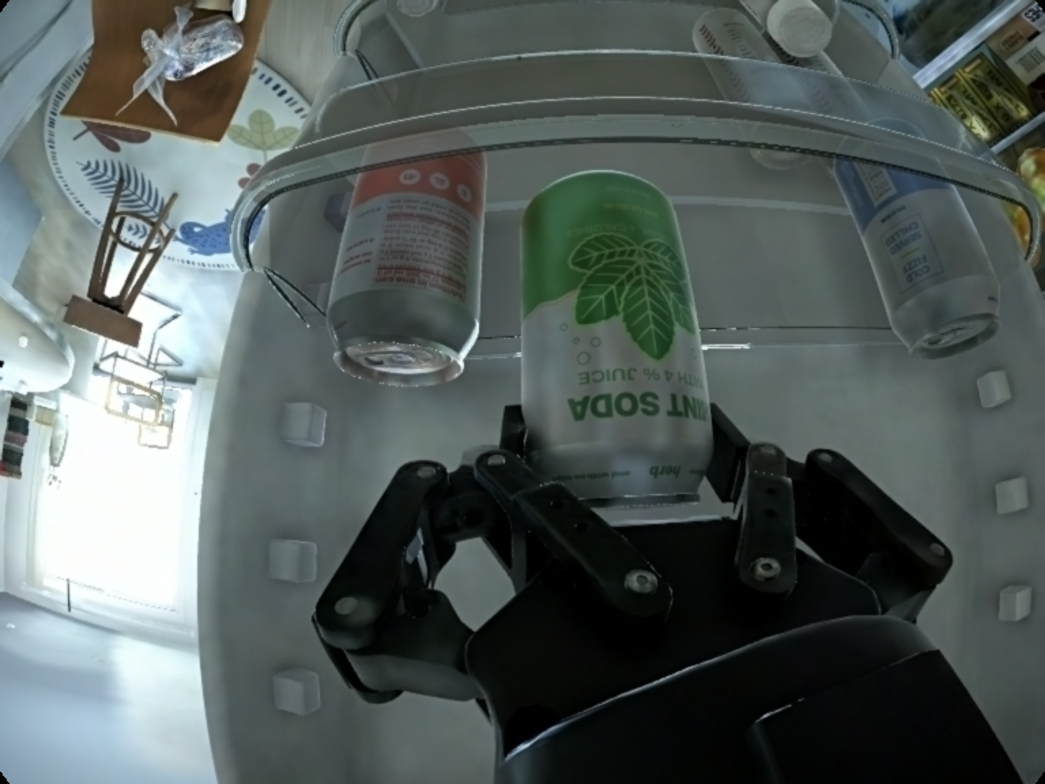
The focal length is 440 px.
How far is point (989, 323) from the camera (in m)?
0.128
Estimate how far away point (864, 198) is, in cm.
16.2
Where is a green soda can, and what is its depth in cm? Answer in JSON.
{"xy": [584, 425], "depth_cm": 12.3}
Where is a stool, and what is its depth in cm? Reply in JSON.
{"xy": [100, 316], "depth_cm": 112.2}
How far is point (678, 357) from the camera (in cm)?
12.8
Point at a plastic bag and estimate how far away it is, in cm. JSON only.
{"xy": [219, 37], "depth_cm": 38.4}
